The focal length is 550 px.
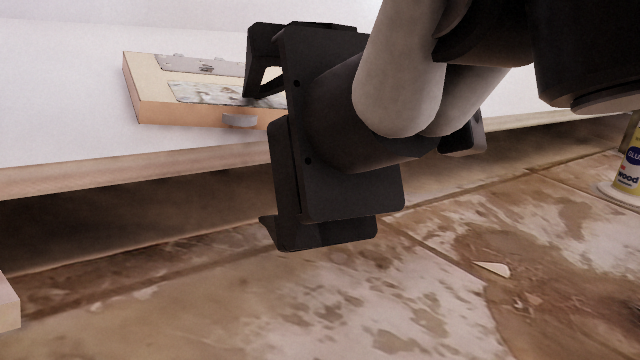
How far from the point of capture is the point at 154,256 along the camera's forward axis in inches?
13.55

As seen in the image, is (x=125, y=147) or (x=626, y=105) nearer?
(x=626, y=105)

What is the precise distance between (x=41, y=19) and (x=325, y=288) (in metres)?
0.470

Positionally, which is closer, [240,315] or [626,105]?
[626,105]

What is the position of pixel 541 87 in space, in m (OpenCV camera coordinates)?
(0.069, -0.029, 0.172)

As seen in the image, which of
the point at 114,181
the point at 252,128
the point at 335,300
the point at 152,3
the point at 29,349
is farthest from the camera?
the point at 152,3

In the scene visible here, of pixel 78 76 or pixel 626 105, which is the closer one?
pixel 626 105

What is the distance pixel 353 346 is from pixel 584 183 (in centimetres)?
47.8

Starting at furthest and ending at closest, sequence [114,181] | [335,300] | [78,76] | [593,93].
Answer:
[78,76] → [335,300] → [114,181] → [593,93]

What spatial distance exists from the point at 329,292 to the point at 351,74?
0.150m

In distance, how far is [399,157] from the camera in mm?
253

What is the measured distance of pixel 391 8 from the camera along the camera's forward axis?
0.658 ft

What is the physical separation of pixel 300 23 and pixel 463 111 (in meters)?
0.119

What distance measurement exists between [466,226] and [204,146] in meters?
0.256

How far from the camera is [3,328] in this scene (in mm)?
259

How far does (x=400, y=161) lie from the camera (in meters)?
0.262

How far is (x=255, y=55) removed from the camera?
0.991 ft

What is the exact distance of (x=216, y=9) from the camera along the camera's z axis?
0.743 meters

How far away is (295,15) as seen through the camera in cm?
83.8

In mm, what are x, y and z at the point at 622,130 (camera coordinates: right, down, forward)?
(565, -92, 1027)

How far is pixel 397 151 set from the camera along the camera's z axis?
24.9cm

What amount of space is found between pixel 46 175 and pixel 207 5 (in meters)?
0.523

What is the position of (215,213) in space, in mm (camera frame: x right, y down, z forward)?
(-79, 25, 414)
